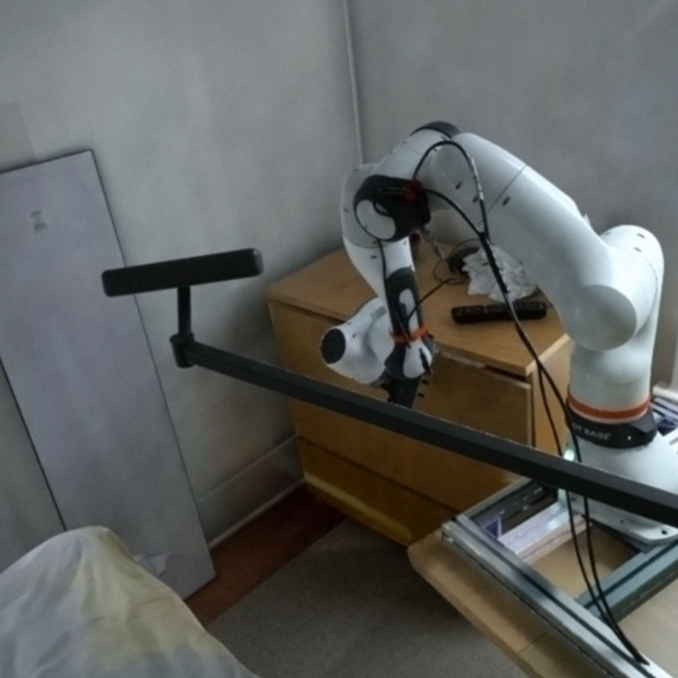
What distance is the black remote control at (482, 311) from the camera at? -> About 1.67 meters.
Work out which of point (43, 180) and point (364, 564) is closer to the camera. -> Point (43, 180).
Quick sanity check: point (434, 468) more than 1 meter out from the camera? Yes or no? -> Yes.
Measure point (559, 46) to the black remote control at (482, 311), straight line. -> About 0.63 meters.
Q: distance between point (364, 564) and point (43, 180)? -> About 1.31 meters.
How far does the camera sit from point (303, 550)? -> About 2.16 meters.
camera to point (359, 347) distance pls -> About 1.40 meters.
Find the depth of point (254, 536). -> About 2.24 meters.
